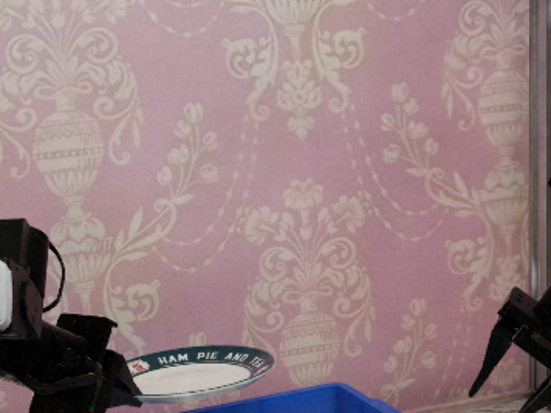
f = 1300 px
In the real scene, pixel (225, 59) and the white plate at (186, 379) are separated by 41 cm, point to point.
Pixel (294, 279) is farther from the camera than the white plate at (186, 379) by 28 cm.
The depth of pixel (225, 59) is 153 cm.
